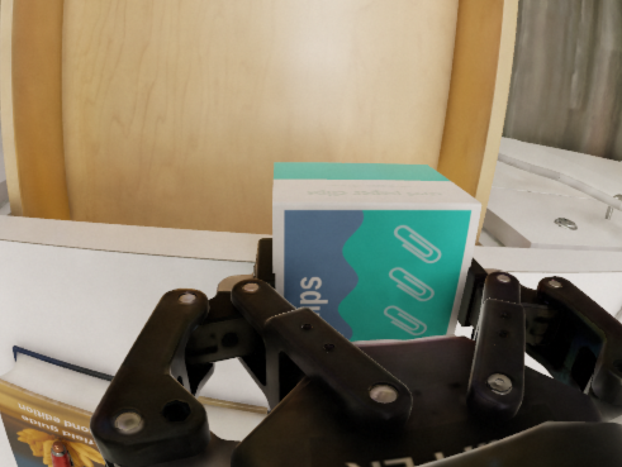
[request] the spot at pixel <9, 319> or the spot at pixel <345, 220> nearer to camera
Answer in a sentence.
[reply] The spot at pixel <345, 220> is closer.
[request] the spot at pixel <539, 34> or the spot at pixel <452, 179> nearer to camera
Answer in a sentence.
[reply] The spot at pixel <452, 179> is closer.
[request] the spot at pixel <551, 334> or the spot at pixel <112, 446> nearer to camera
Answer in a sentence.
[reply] The spot at pixel <112, 446> is closer.
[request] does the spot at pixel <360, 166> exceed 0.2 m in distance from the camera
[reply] No
